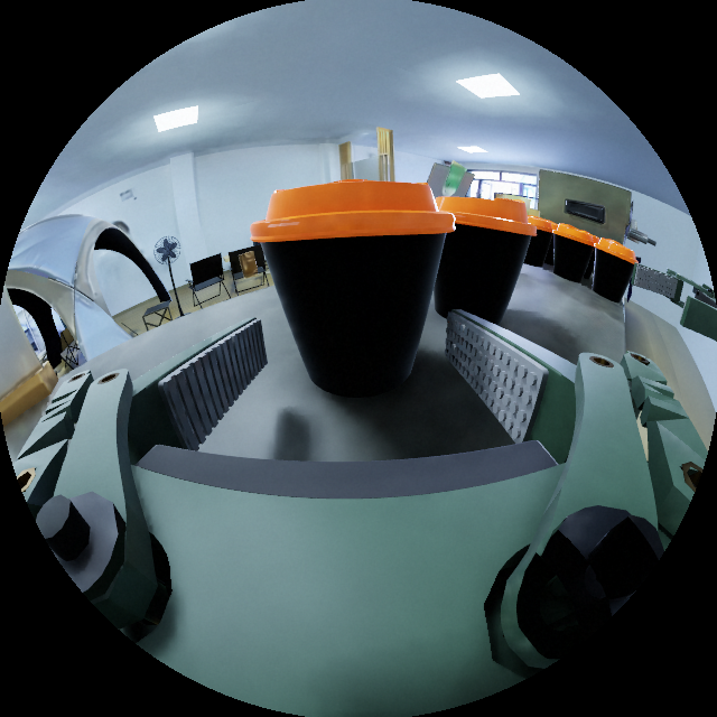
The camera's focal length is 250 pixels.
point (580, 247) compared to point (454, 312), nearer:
Point (454, 312)
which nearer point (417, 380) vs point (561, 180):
Point (417, 380)
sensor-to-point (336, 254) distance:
7.4 centimeters
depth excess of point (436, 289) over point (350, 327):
9.5 centimeters
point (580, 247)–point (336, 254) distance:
47.0 centimeters
